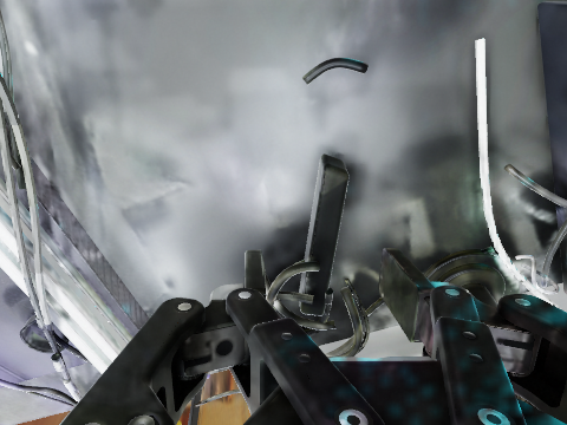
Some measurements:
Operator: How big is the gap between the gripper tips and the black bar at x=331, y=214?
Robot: 0.090 metres
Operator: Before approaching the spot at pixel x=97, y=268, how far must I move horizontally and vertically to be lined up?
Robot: 0.145 metres to the left, 0.055 metres down
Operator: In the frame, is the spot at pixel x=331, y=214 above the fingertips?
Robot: yes
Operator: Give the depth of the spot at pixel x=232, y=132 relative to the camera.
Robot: 0.255 metres
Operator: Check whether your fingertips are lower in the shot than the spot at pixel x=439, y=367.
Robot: no
